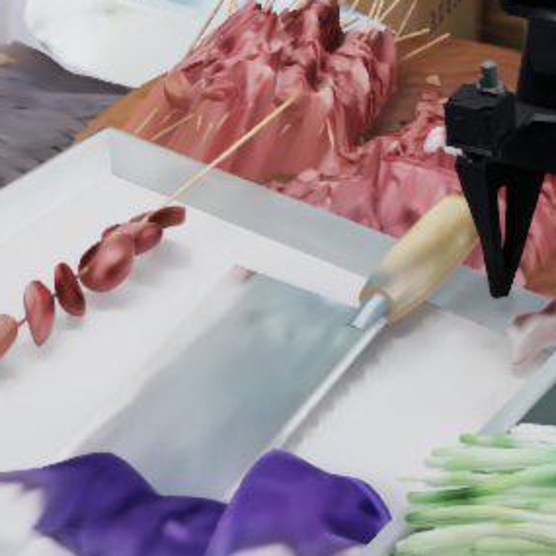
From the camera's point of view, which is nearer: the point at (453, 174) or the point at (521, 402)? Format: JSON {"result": "point at (521, 402)"}
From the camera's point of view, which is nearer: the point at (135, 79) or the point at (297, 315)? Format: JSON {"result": "point at (297, 315)"}
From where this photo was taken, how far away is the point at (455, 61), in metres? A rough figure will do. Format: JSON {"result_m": 1.5}
